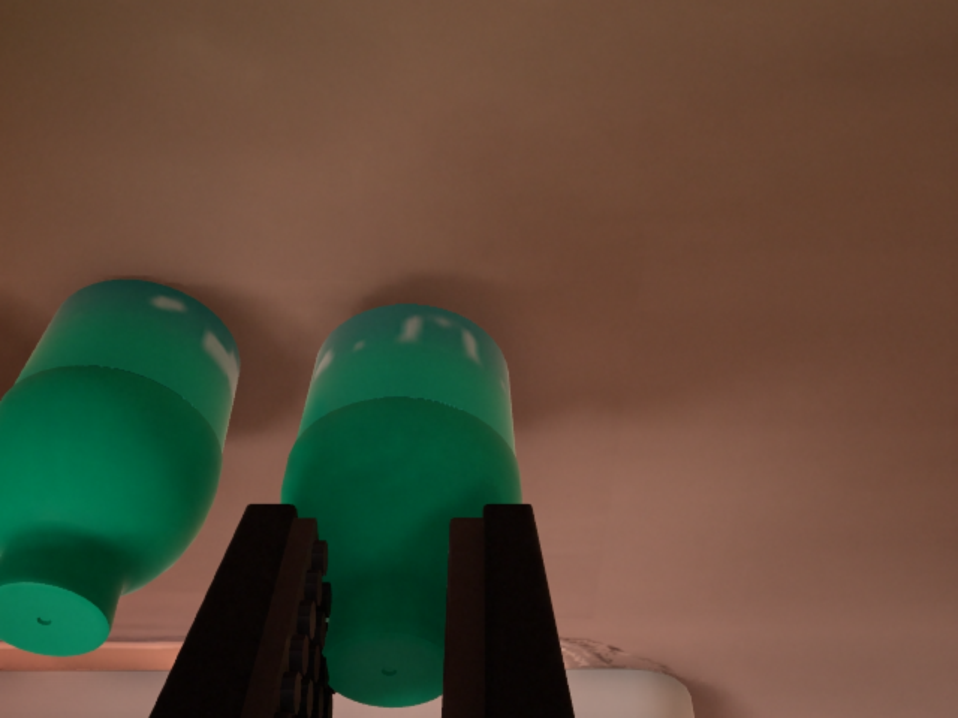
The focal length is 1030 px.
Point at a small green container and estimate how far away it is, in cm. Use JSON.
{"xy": [126, 495], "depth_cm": 10.4}
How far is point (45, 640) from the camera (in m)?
0.10
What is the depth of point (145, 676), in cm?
17.9
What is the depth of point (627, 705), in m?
0.17
